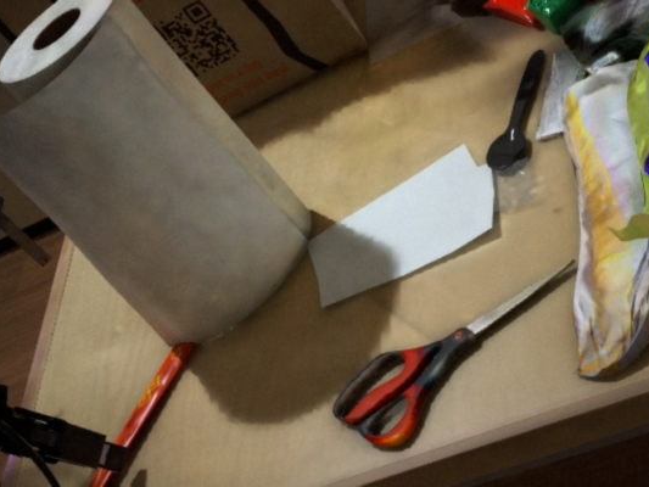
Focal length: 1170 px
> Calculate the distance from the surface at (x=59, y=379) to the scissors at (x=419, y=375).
distance from the surface at (x=59, y=379) to the scissors at (x=419, y=375) is roughly 411 millimetres
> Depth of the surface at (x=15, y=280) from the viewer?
The camera sees the surface at (x=15, y=280) at a depth of 2882 millimetres.
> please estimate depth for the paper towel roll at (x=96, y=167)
The distance from the camera to the paper towel roll at (x=96, y=167) is 895 millimetres.
